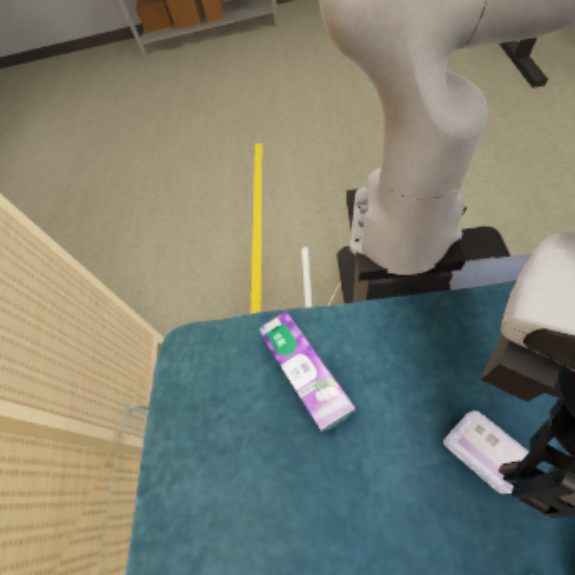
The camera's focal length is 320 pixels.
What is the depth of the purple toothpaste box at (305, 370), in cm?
47.2
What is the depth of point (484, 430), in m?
0.40
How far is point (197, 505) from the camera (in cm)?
43.0
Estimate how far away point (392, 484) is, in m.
0.41
